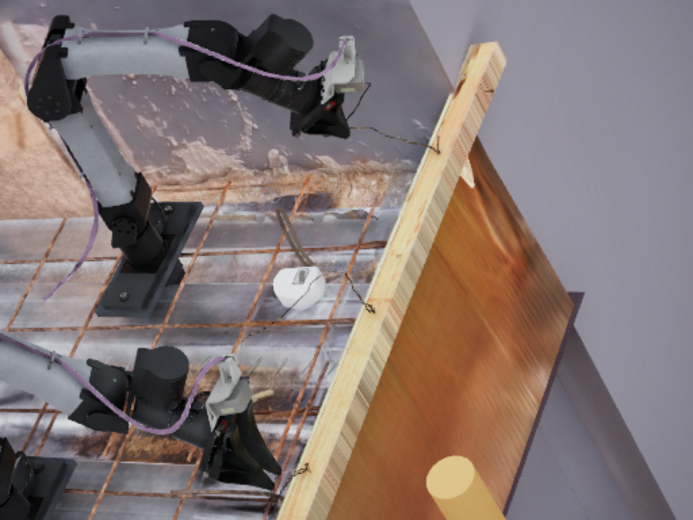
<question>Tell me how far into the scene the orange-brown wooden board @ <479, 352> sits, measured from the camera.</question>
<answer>11.6 ft</answer>
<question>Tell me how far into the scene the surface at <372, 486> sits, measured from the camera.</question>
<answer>10.8 ft</answer>
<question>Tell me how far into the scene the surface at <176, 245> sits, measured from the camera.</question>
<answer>11.9 ft</answer>
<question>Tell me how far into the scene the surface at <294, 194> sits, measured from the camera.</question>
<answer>12.1 ft</answer>
